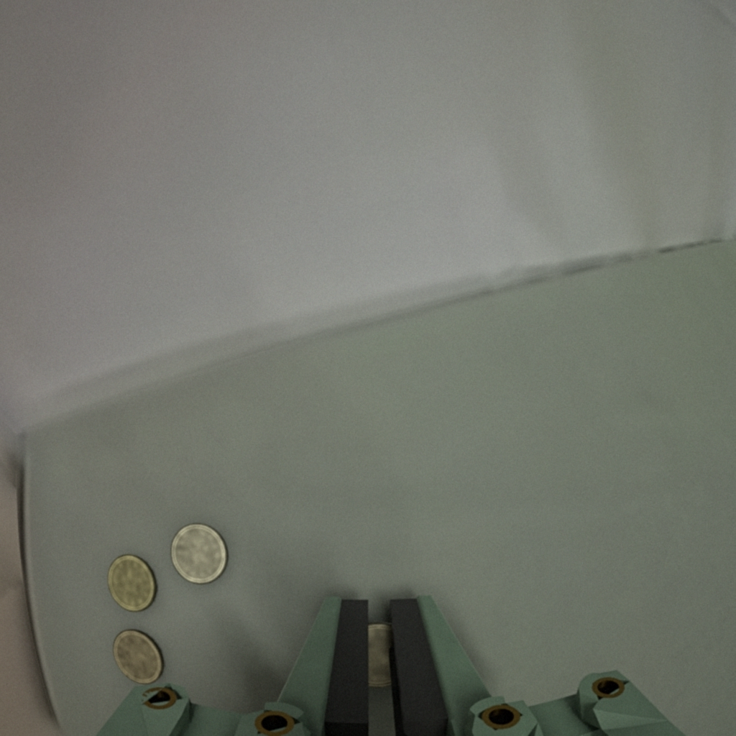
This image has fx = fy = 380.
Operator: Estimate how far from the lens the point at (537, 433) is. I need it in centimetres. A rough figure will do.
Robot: 14 centimetres
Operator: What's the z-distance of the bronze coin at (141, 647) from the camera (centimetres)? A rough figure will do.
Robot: 9 centimetres
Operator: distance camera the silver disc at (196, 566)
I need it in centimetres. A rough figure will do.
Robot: 11 centimetres
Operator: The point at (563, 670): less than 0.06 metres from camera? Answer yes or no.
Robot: no
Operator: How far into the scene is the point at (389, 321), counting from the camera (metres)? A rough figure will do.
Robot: 0.16 metres
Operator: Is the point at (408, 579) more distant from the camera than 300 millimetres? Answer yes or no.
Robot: no
